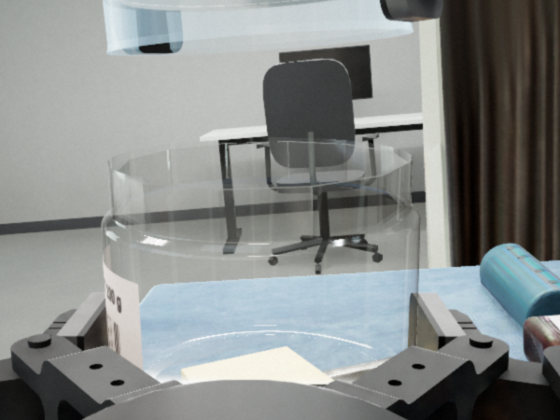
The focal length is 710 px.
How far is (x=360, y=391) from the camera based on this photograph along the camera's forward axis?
116mm

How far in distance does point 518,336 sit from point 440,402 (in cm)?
53.0

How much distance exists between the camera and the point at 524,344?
22.04 inches

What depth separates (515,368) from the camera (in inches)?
6.13

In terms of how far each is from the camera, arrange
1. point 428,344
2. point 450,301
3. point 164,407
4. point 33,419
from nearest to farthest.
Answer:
point 164,407 → point 33,419 → point 428,344 → point 450,301

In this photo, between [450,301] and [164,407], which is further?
[450,301]

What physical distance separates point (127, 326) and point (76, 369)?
36 millimetres

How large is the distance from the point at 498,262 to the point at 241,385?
68.3cm

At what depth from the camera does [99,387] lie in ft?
0.402

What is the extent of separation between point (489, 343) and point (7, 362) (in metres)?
0.107

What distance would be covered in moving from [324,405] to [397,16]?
0.378 feet

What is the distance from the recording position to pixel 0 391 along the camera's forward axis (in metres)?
0.149

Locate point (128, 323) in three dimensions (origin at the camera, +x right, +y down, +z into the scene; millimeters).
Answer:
(-36, 27, 166)

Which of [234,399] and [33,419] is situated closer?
[234,399]

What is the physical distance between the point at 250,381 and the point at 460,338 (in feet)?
0.308

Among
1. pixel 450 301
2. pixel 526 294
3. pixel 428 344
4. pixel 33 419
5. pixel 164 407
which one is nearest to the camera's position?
pixel 164 407

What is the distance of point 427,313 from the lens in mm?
180

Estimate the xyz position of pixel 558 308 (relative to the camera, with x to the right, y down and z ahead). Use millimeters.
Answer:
(235, 83, 599)

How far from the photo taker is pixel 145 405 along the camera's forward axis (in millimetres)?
75

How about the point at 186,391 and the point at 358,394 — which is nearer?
the point at 186,391

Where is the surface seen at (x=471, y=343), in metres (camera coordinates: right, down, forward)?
(0.042, 0.029, 0.155)

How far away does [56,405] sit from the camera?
133 mm

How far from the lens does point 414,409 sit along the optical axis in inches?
4.66
